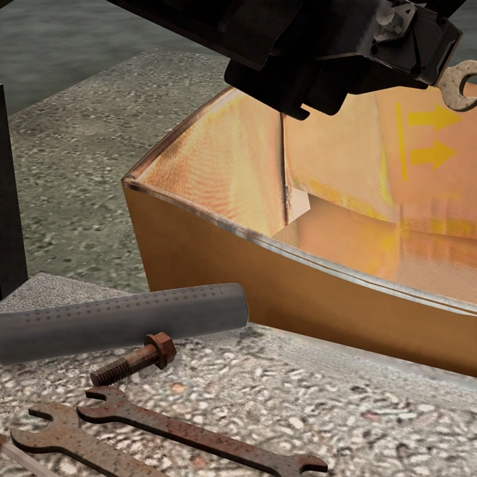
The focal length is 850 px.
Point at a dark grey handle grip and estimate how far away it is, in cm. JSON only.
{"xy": [18, 330], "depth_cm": 41.7}
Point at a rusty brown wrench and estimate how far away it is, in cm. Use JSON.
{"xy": [118, 399], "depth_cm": 39.9}
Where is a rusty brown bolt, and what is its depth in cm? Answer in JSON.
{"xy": [108, 375], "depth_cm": 41.0}
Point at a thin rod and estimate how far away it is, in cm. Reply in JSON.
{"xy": [10, 451], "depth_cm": 36.7}
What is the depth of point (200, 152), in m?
0.631
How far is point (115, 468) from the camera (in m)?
0.357
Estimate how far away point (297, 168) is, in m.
0.723
